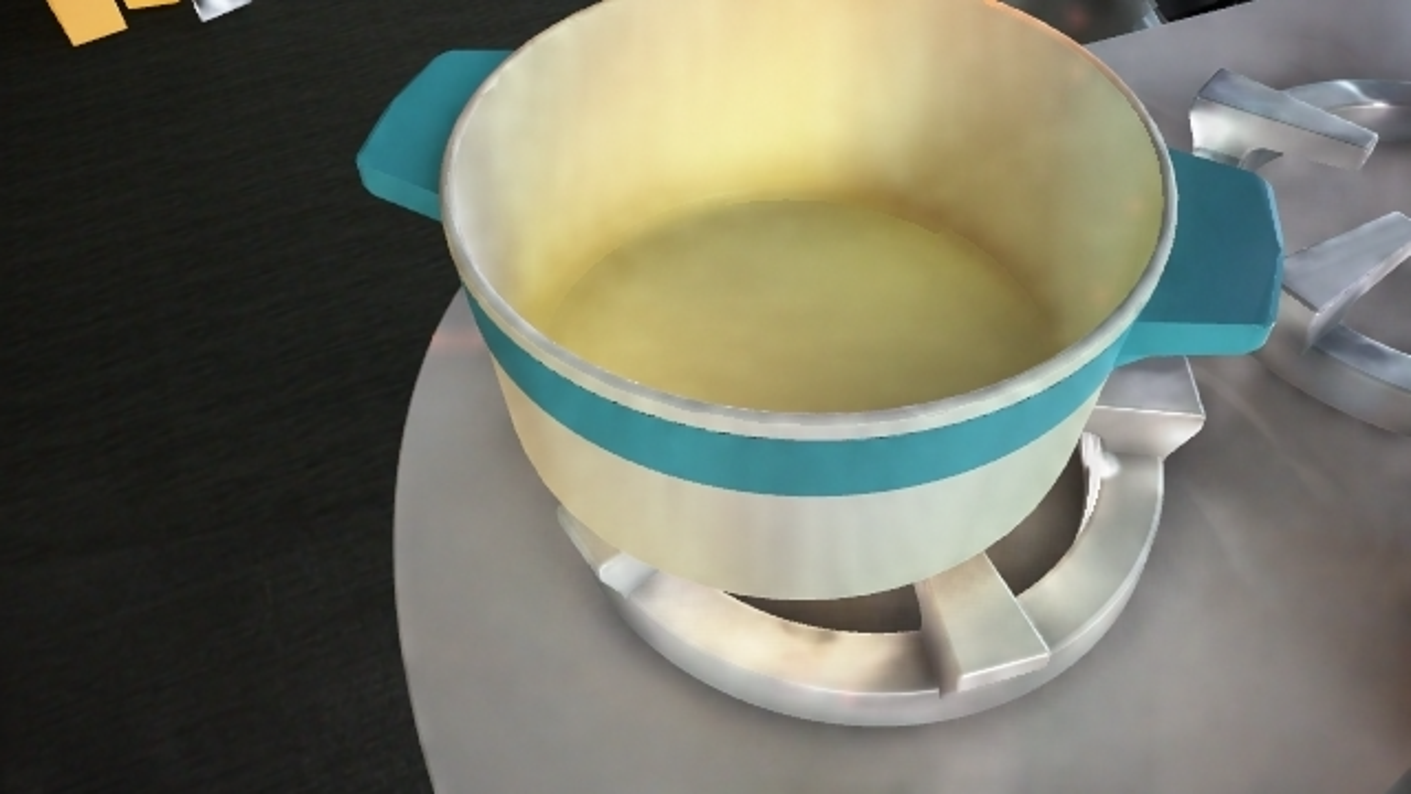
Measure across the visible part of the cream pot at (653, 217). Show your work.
True span ≈ 12.9 cm
Edges: (513, 422), (1105, 64)
Apparent span = sqrt((1105 - 513)^2 + (422 - 64)^2) = 692 px
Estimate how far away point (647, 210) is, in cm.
27.1
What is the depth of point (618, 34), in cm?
23.9
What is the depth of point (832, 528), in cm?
18.3
